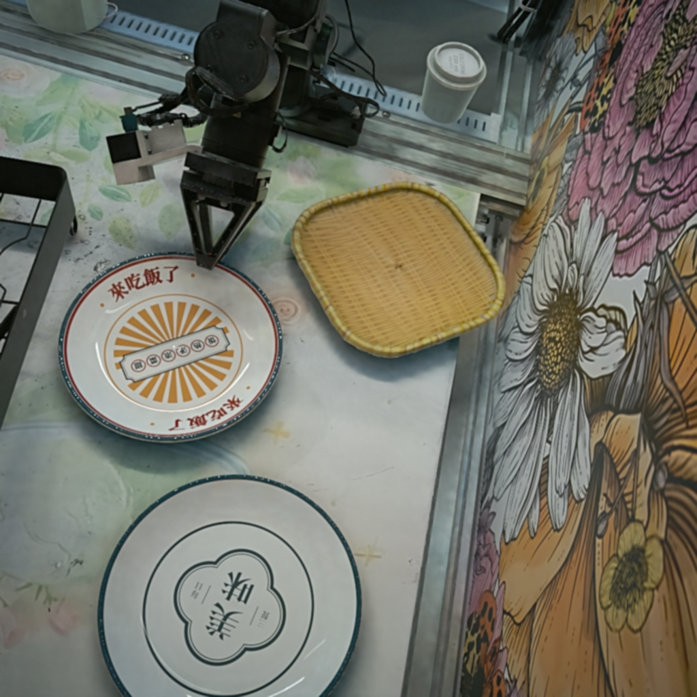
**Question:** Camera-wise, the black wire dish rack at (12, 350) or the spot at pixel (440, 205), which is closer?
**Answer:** That would be the black wire dish rack at (12, 350).

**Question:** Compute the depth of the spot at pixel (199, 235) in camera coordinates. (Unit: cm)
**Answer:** Estimated at 66.0 cm.

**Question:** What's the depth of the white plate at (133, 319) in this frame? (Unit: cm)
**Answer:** About 67.4 cm from the camera.

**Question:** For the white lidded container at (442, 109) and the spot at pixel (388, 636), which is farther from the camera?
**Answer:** The farther one is the white lidded container at (442, 109).

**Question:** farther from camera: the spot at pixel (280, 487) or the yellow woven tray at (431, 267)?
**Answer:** I'd go with the yellow woven tray at (431, 267).

